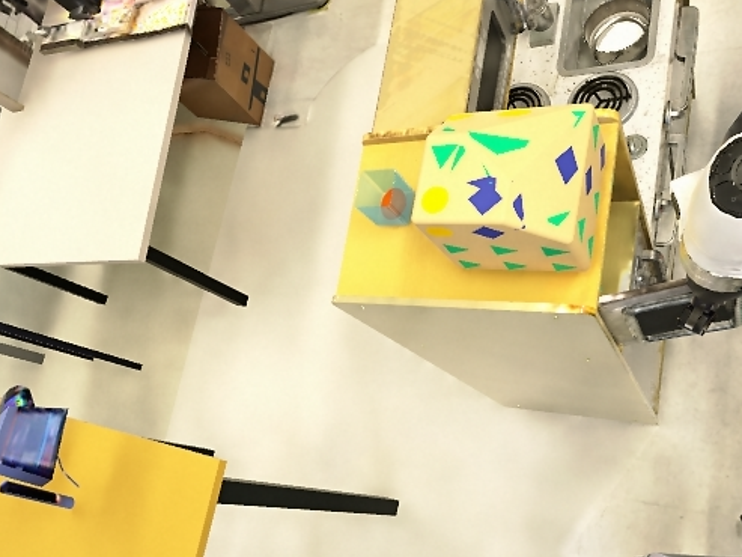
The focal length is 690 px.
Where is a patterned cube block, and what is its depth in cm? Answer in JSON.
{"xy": [539, 155], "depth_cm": 79.8}
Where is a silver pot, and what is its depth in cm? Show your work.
Location: (628, 35)
Endpoints: (600, 4), (637, 54)
Size in pixels = √((637 - 600)² + (54 - 4)²) = 62 px
Real size ≈ 13.7 cm
Depth = focal length × real size / size in pixels = 690 × 13.7 / 62 = 152.5 cm
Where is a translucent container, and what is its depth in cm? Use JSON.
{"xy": [367, 184], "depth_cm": 104.0}
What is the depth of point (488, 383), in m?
1.557
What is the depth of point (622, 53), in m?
1.412
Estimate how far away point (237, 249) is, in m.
2.557
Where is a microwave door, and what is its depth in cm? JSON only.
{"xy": [489, 77], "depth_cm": 117.7}
